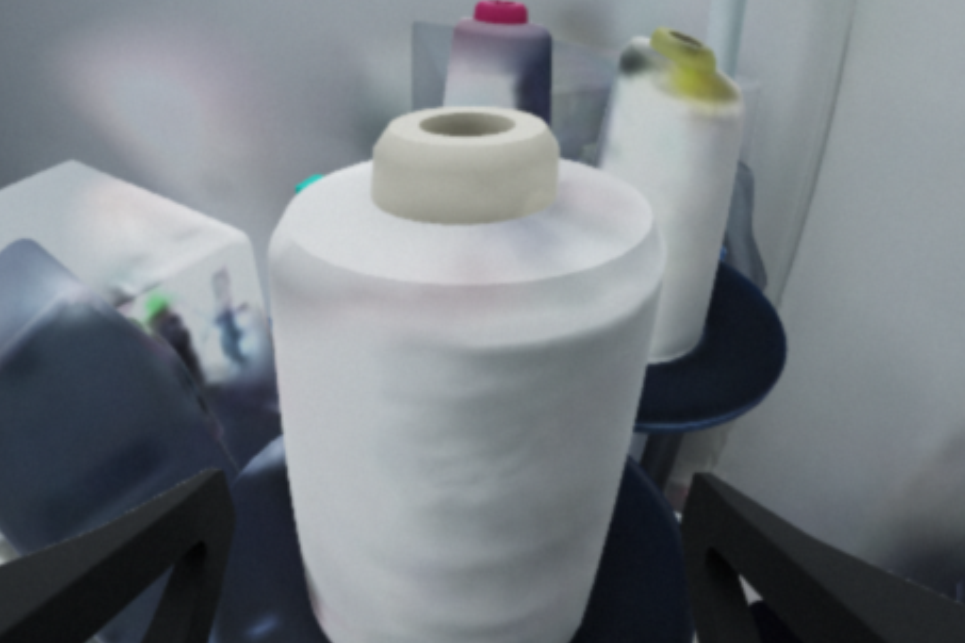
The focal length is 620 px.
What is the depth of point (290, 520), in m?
0.17
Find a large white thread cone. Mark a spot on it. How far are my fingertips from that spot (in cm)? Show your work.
Where the fingertips would meet: at (455, 504), depth ≈ 11.0 cm
Large white thread cone: at (448, 418), depth ≈ 7.7 cm
Forward = object depth - fingertip depth = 7.7 - 11.0 = -3.3 cm
Right of the fingertips ≈ 0.0 cm
Down from the fingertips ≈ -2.5 cm
Total distance = √(forward² + right² + down²) = √((-3.3)² + 0.0² + (-2.5)²) = 4.1 cm
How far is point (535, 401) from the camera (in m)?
0.08
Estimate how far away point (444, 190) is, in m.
0.08
